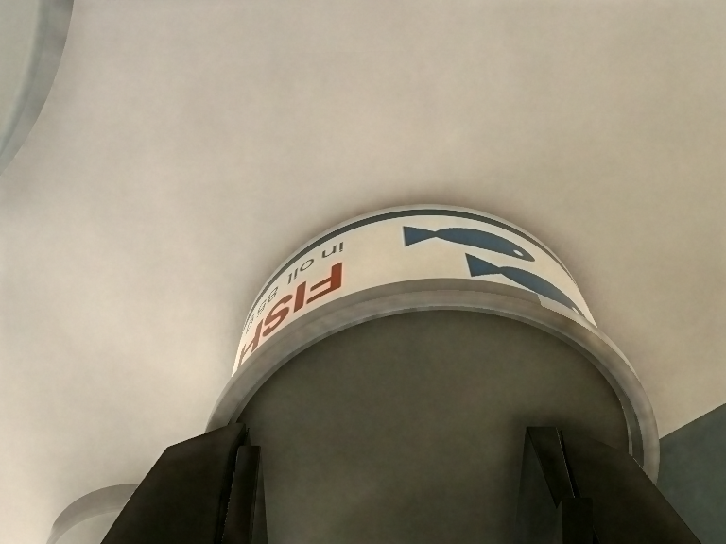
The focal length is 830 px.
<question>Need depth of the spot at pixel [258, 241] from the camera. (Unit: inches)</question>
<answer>5.3 inches</answer>
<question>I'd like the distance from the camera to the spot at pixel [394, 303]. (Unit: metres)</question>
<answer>0.103 metres</answer>
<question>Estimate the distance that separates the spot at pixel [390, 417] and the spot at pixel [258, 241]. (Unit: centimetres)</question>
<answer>3.8 centimetres</answer>
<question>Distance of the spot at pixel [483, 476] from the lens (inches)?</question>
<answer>4.7 inches</answer>
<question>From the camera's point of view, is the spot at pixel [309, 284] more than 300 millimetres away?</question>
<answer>nope</answer>
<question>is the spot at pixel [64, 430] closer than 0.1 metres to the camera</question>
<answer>nope</answer>
